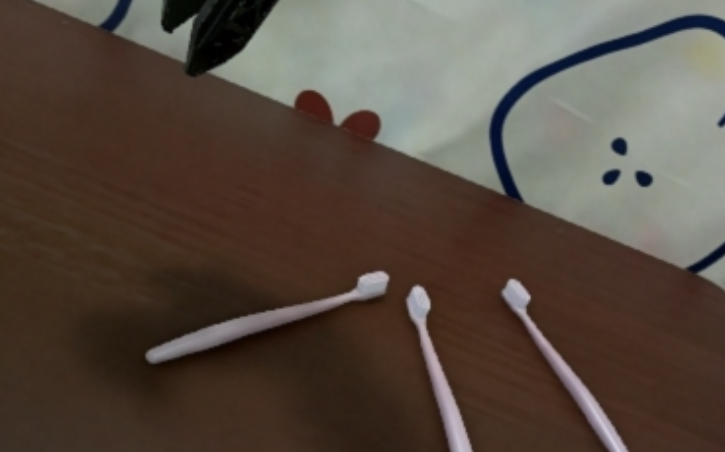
shallower of the point at [590, 333] and the point at [0, 374]:
point at [0, 374]
the point at [40, 236]/the point at [615, 246] farther from lens:
point at [615, 246]
range to the point at [105, 156] (metres):
0.611
the point at [484, 225] depth estimate (metres):
0.699
the point at [507, 368] depth (metres):
0.533
estimated 3D distance, the point at [40, 236] to the point at [507, 368] (metres):
0.322
